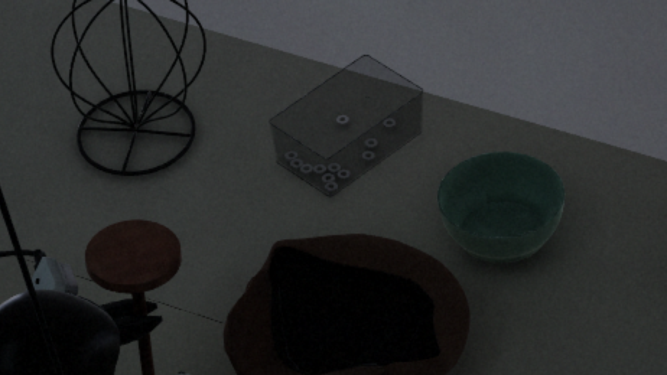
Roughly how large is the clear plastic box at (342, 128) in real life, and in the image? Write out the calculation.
Real size: about 16.3 cm
Edge pixels: (285, 168), (411, 81)
Apparent size = sqrt((411 - 285)^2 + (168 - 81)^2) = 153 px
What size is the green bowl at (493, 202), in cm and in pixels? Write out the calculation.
Real size: about 12.7 cm
Edge pixels: (438, 206), (562, 206)
Apparent size = 562 - 438 = 124 px
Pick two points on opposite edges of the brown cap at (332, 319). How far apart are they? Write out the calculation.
Real size: about 24.0 cm
Edge pixels: (227, 319), (470, 319)
Apparent size = 470 - 227 = 243 px
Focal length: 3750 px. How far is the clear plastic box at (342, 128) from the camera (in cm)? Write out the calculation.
Distance from the camera = focal length * real size / apparent size = 3750 * 16.3 / 153 = 399.5 cm
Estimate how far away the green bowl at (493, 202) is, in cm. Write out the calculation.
Distance from the camera = focal length * real size / apparent size = 3750 * 12.7 / 124 = 384.1 cm
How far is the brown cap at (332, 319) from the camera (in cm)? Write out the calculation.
Distance from the camera = focal length * real size / apparent size = 3750 * 24.0 / 243 = 370.4 cm
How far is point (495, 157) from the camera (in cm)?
387.9
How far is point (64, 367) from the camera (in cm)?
310.7
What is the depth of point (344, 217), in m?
3.916
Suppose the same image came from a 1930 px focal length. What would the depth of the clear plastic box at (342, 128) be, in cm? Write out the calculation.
Distance from the camera = focal length * real size / apparent size = 1930 * 16.3 / 153 = 205.6 cm
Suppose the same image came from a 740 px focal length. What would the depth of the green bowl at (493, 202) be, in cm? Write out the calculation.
Distance from the camera = focal length * real size / apparent size = 740 * 12.7 / 124 = 75.8 cm
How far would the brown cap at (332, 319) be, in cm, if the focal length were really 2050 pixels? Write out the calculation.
Distance from the camera = focal length * real size / apparent size = 2050 * 24.0 / 243 = 202.5 cm
